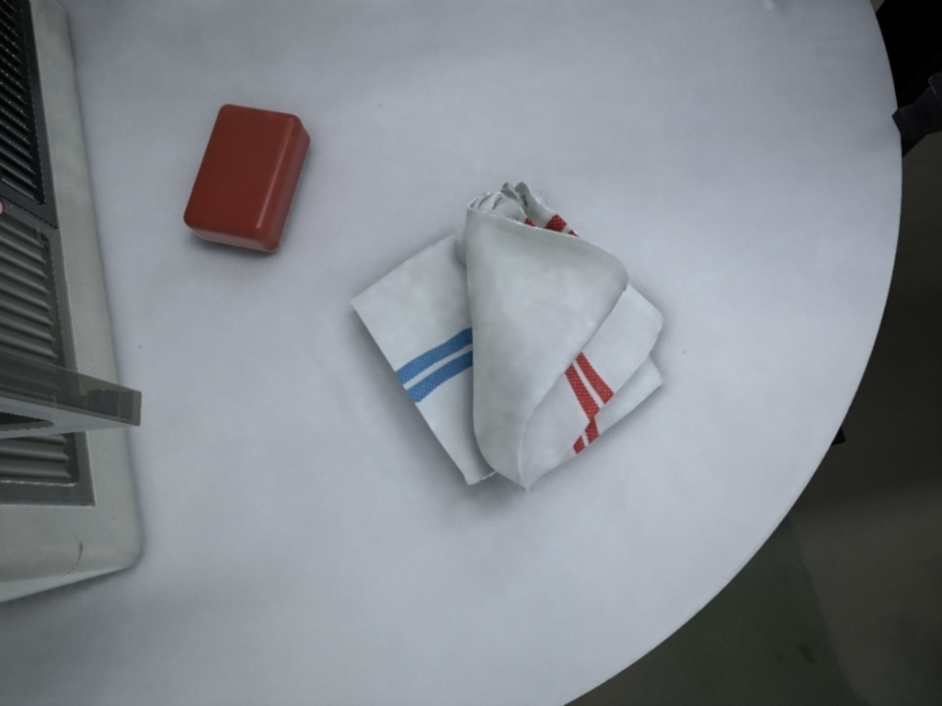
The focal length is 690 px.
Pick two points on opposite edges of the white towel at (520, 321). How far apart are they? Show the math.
True size ~ 16.1 cm
Edges: (454, 241), (608, 428)
Size in the image = sqrt((608 - 454)**2 + (428 - 241)**2) = 242 px
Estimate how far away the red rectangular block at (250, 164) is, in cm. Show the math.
True size ~ 10.1 cm
Edges: (227, 243), (267, 110)
Size in the image = sqrt((267 - 227)**2 + (243 - 110)**2) = 139 px
Distance from the camera = focal length * true size / size in the image = 690 * 10.1 / 139 = 50.1 cm
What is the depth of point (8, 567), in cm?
35.2
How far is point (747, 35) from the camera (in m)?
0.52
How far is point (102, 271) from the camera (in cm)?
51.9
